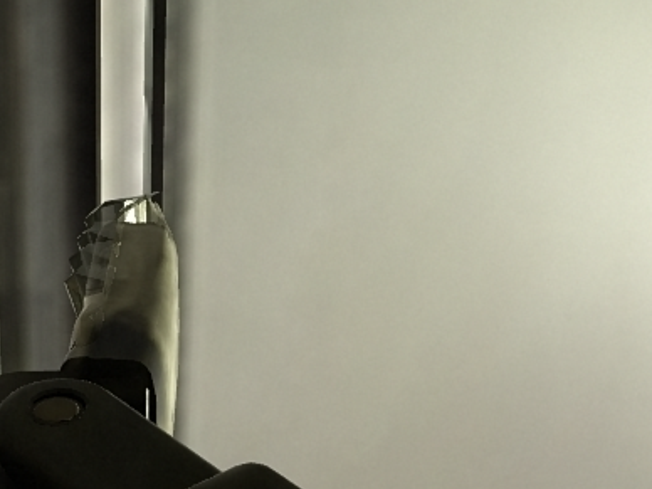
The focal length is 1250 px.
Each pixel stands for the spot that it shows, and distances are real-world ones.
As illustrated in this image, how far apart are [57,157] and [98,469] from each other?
119mm

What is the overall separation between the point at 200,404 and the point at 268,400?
1.5 cm

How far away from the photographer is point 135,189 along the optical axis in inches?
8.20

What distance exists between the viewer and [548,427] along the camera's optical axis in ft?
0.98

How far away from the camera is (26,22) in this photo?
201 mm

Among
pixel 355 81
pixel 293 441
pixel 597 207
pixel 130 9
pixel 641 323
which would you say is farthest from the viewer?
pixel 641 323

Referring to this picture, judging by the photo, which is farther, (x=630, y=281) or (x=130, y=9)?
(x=630, y=281)

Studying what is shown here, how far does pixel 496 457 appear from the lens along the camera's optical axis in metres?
0.29

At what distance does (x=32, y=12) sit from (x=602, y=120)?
0.12 metres

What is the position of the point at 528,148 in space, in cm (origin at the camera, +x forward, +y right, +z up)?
(25.6, 4.1, 2.0)

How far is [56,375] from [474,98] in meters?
0.13

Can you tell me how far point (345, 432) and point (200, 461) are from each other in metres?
0.16

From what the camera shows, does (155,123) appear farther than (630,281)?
No

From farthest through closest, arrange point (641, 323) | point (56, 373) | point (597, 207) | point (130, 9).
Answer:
point (641, 323)
point (597, 207)
point (130, 9)
point (56, 373)

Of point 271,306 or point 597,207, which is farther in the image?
point 597,207

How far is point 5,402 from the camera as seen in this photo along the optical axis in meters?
0.11

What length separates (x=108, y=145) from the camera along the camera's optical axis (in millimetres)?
202

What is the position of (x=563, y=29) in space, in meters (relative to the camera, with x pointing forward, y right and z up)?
(0.247, 0.047, 0.042)

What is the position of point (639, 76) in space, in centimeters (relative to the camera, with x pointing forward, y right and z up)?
(26.5, 6.6, 3.5)

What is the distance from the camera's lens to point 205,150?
0.695ft

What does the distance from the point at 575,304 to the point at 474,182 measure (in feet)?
0.17

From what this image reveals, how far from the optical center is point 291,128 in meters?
0.22

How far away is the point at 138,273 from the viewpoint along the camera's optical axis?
0.465 feet
